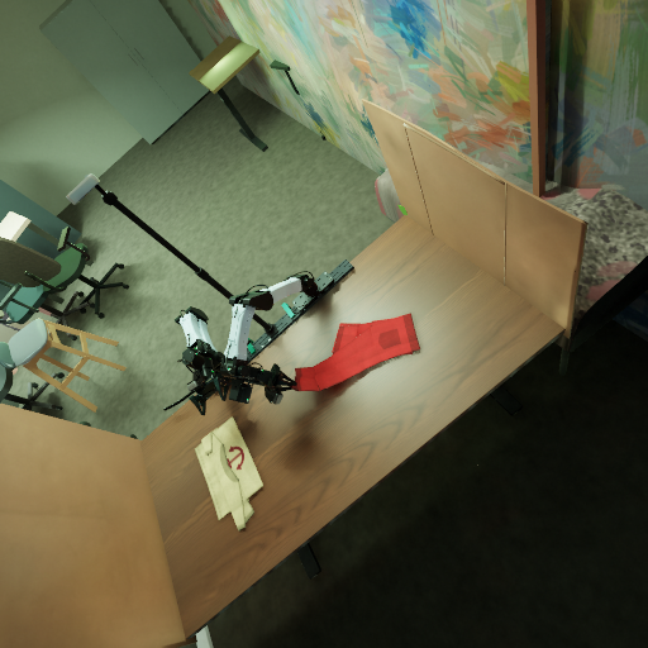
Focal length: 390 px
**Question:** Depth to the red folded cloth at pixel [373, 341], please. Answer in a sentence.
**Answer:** The distance from the camera to the red folded cloth at pixel [373, 341] is 1.45 m.

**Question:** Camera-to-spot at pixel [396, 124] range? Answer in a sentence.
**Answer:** The range from the camera to the spot at pixel [396, 124] is 1.15 m.

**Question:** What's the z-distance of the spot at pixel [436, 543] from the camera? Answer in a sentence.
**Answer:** From the lens, the spot at pixel [436, 543] is about 1.71 m away.

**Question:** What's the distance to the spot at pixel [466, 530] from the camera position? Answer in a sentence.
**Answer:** The spot at pixel [466, 530] sits 1.68 m from the camera.

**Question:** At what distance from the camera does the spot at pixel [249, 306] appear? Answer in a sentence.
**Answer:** Measured from the camera, the spot at pixel [249, 306] is 1.28 m away.

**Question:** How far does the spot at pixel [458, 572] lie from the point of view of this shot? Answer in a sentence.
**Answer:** The distance between the lens and the spot at pixel [458, 572] is 1.63 m.

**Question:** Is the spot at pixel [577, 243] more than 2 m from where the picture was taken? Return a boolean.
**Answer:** false

